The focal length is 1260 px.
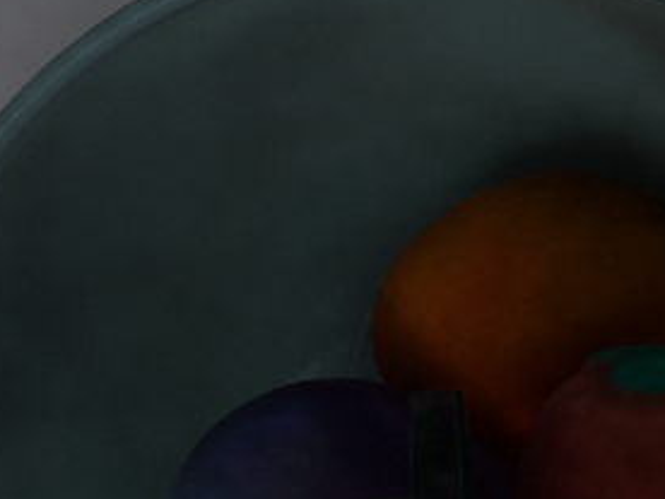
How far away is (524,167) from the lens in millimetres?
229

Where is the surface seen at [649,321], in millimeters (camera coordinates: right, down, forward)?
(48, 11, 188)

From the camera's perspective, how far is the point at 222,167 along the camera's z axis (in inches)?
8.55

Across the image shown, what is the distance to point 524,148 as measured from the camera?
226mm

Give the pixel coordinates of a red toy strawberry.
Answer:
(654, 495)

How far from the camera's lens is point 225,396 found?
247 mm

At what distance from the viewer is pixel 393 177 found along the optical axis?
235 millimetres

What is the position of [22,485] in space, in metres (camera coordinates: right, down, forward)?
(-0.051, 0.039, 0.213)

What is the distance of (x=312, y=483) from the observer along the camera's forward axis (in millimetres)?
176

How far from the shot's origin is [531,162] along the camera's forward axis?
228 millimetres

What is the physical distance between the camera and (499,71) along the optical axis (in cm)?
20.3
